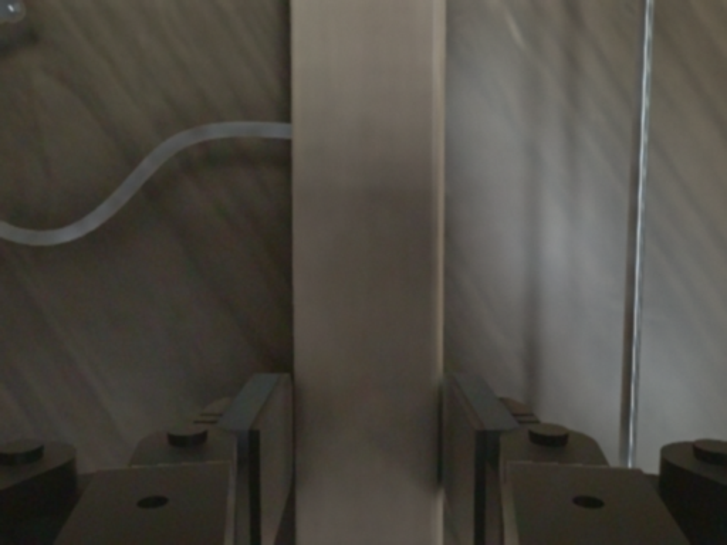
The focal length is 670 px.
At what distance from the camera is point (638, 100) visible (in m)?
0.114

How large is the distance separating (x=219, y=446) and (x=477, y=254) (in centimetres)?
7.7

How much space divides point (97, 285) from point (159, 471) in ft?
0.301

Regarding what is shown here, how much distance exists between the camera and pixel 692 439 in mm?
143

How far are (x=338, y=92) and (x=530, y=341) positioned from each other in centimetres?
6.7

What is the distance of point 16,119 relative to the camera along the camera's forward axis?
0.141 metres

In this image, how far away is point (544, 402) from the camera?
0.470 feet

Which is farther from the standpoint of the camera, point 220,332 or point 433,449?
point 220,332

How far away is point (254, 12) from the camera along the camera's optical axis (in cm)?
13.9

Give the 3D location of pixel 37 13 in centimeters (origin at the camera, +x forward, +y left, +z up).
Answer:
(14.0, 6.8, 5.4)

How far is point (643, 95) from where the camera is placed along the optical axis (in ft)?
0.372

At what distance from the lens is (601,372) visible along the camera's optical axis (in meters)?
0.143

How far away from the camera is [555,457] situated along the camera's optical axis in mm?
78

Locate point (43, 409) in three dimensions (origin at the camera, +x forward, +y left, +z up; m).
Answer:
(0.144, 0.069, -0.030)

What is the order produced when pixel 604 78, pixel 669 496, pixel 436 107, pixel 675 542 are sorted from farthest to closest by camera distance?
pixel 604 78 > pixel 436 107 > pixel 669 496 > pixel 675 542

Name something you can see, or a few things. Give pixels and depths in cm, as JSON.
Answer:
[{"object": "wooden bar", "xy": [351, 274], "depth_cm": 11.7}]

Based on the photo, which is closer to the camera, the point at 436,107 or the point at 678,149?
the point at 436,107
